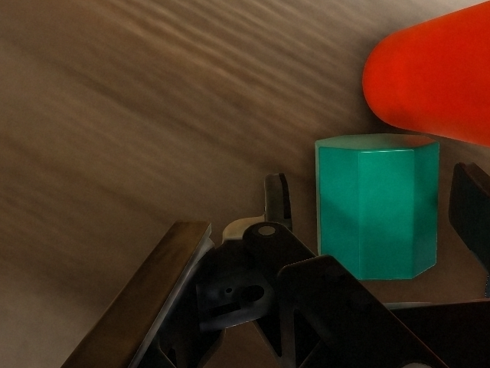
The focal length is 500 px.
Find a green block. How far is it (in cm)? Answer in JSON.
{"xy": [392, 191], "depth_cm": 14.5}
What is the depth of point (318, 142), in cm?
16.4
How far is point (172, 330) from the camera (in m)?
0.10
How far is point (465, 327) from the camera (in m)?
0.09
